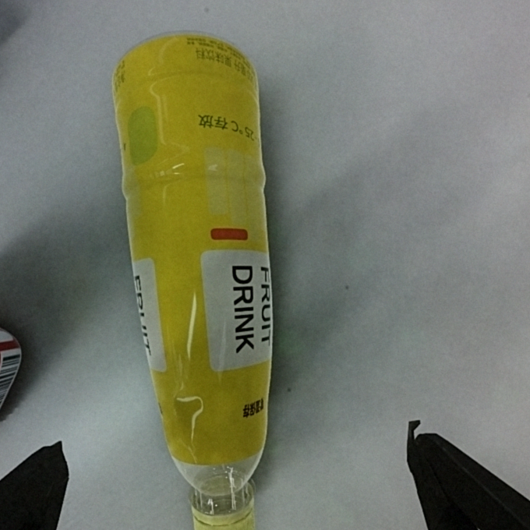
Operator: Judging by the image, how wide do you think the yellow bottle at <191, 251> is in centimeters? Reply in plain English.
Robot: Around 5.9 cm, I'd say.
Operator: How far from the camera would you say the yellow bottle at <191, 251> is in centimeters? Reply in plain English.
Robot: Close to 12.2 cm.
